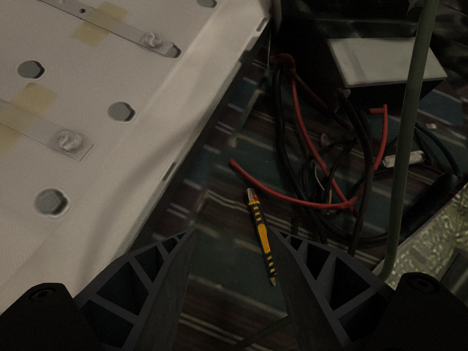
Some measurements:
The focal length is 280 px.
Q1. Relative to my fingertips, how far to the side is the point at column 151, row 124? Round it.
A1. Taken left-right from the claw, the point at column 151, row 124 is located 6 cm left.

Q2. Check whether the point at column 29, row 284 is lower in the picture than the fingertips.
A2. Yes.

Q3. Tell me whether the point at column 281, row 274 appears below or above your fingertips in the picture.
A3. The point at column 281, row 274 appears below the fingertips in the picture.

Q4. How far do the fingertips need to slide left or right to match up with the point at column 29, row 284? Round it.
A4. Measured left/right from the fingertips, the point at column 29, row 284 sits 11 cm left.

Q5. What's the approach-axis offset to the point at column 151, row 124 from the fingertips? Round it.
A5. Along where the gripper points, the separation between its tips and the point at column 151, row 124 is 10 cm.

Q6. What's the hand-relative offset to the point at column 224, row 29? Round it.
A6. To bring the fingertips to the point at column 224, row 29, the gripper must move 1 cm left, 11 cm up and 17 cm forward.

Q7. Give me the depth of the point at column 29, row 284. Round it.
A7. From where the picture was taken, the point at column 29, row 284 is about 15 cm away.

